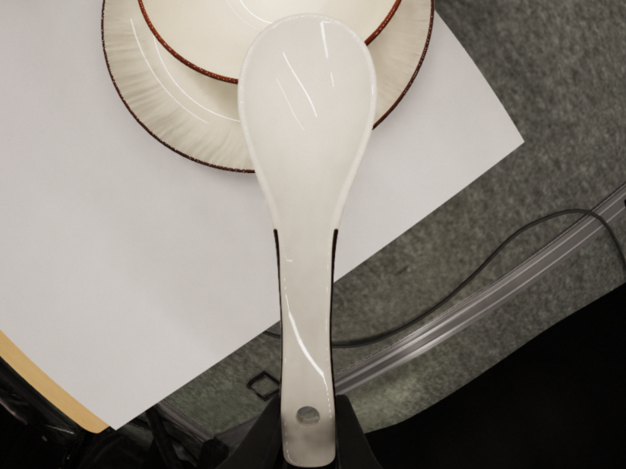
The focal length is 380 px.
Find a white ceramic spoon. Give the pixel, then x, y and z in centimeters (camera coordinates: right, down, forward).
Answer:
[307, 121], at (-0.2, -3.7, 11.8)

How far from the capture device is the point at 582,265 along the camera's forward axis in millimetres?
917

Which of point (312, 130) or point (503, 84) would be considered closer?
point (312, 130)

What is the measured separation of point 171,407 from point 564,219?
1.43 m

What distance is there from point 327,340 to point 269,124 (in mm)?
67

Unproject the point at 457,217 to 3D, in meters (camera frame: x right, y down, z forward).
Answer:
(0.355, -0.042, 0.882)

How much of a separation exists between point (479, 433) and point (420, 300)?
46.3cm

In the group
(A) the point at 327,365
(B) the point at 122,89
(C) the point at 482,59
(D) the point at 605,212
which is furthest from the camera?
(D) the point at 605,212

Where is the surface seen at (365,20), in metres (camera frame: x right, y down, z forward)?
(0.023, -0.100, 0.155)

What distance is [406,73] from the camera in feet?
0.58

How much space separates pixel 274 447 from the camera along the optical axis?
0.08 metres

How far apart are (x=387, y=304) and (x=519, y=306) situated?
0.41 meters

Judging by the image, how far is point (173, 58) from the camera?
19.3cm

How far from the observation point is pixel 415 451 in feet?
3.49

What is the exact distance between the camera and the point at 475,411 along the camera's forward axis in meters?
1.01

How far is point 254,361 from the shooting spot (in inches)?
43.90

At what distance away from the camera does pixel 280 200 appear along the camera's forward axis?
0.347 ft

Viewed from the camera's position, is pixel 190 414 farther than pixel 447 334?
Yes
